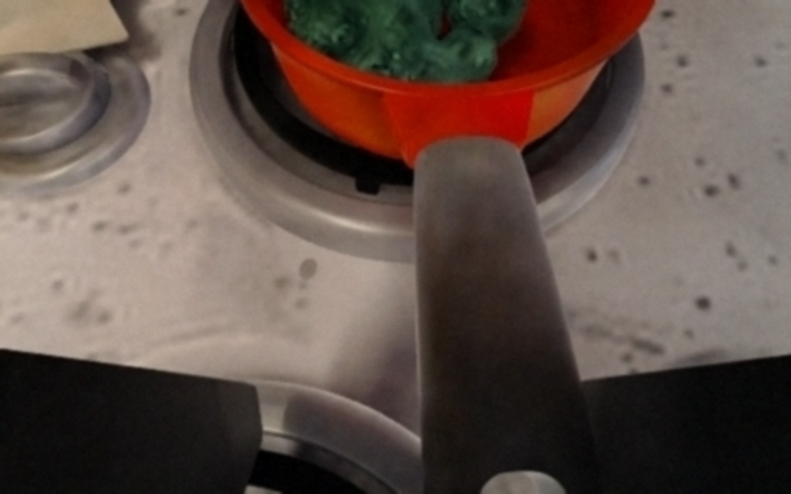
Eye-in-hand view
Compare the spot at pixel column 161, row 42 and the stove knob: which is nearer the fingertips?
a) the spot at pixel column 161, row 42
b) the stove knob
b
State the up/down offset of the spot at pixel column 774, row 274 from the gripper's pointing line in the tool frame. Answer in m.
up 0.006 m
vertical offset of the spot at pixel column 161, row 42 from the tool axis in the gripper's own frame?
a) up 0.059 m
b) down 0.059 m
a
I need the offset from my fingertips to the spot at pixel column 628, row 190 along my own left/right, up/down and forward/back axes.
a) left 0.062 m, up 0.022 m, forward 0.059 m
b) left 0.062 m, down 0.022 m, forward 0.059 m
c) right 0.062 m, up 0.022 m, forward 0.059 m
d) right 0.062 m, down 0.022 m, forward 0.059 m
c
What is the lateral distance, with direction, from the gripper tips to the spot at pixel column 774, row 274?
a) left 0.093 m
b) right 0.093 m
b
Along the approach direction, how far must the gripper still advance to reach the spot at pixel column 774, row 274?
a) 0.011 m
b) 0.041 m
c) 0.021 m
b
